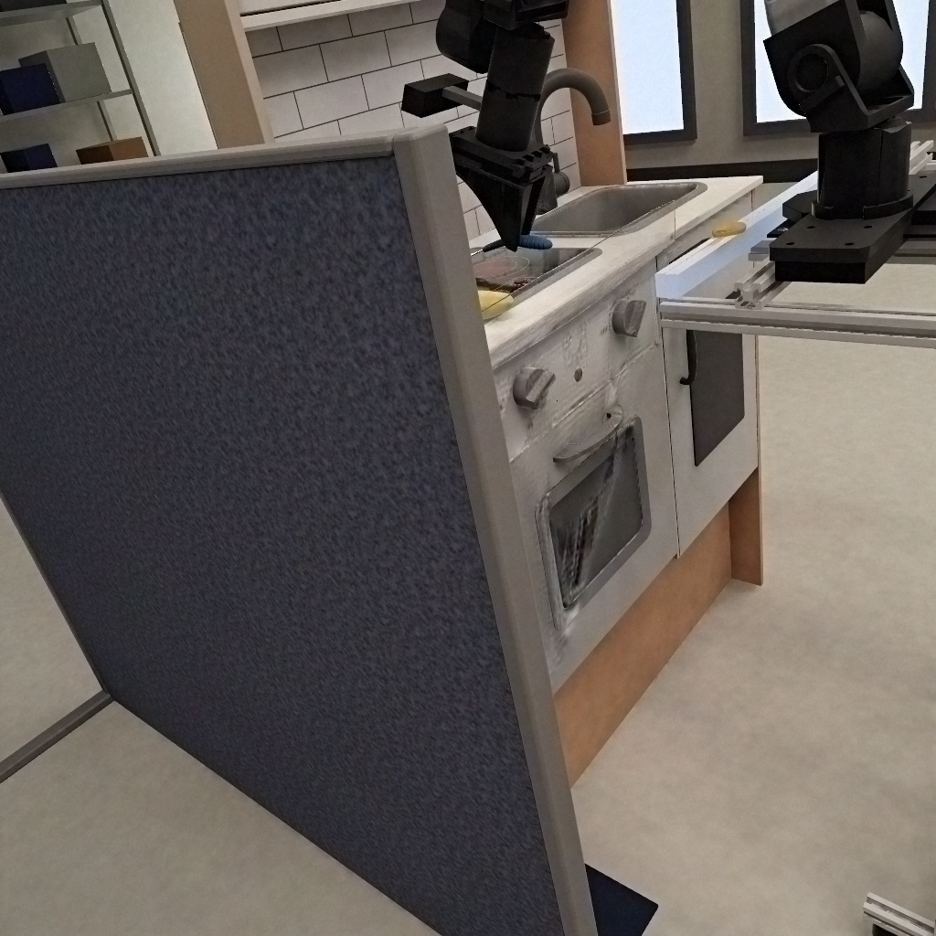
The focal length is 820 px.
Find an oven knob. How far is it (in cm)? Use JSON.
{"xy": [528, 382], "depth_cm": 76.9}
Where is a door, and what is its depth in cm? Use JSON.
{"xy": [716, 374], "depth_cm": 111.4}
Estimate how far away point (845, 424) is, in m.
1.834
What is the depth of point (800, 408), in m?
1.939
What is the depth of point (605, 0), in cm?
110.5
